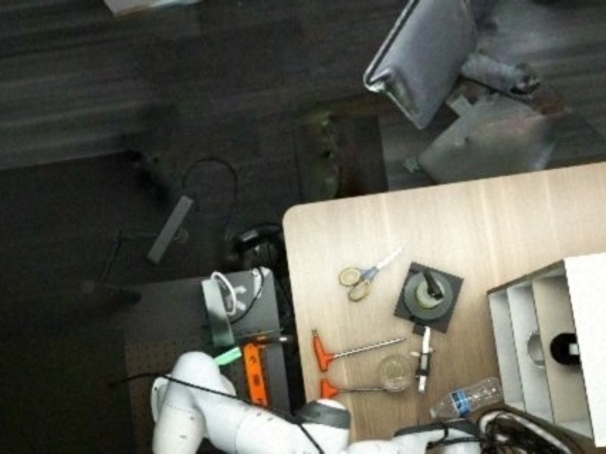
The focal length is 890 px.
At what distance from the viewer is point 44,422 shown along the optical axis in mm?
2309

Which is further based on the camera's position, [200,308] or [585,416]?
[200,308]

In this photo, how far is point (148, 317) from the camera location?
242.0 centimetres

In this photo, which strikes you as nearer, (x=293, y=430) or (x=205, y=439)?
(x=293, y=430)

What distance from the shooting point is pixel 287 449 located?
181.5 cm

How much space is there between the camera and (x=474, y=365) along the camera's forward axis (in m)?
2.377

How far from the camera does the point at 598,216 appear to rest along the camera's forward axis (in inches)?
94.81

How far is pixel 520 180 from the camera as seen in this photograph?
2.434 meters

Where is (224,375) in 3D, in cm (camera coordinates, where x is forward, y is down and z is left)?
(233.6, 39.0, 20.5)

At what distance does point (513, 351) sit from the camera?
236.0cm

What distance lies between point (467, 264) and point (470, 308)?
0.119 m

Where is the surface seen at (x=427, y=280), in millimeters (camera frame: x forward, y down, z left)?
(2147, 129, -302)

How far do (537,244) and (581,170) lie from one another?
0.779ft

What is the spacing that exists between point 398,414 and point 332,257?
457 mm

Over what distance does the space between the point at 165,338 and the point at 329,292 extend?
464 millimetres

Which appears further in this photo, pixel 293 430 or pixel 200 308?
pixel 200 308

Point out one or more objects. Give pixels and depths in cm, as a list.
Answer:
- orange spirit level (257,375): 234.2 cm
- water bottle (464,400): 230.3 cm
- yellow handled scissors (368,275): 241.4 cm
- clear plastic cup (399,368): 238.5 cm

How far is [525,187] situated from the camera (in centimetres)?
243.0
